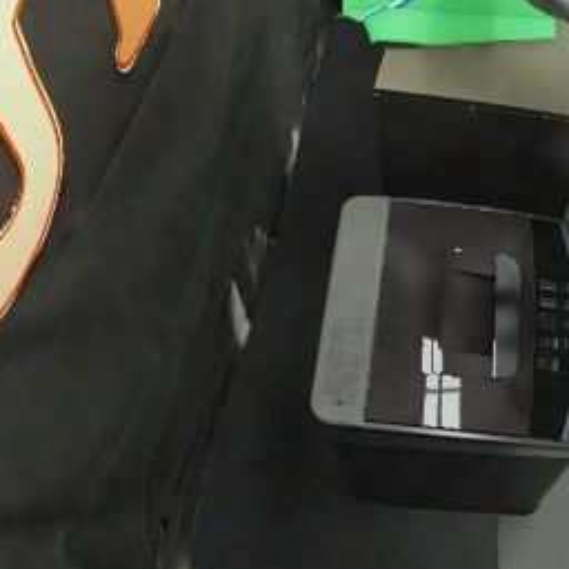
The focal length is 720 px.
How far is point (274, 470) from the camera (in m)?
1.76
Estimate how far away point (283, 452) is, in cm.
178.4
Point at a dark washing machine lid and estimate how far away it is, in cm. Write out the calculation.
Pixel: (461, 361)
Opposite edges: (380, 311), (532, 327)
Size in pixels = √((532 - 380)² + (327 - 311)²) = 153 px
True size ≈ 25.9 cm
Depth = focal length × true size / size in pixels = 720 × 25.9 / 153 = 121.9 cm
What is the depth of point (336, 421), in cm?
111.0
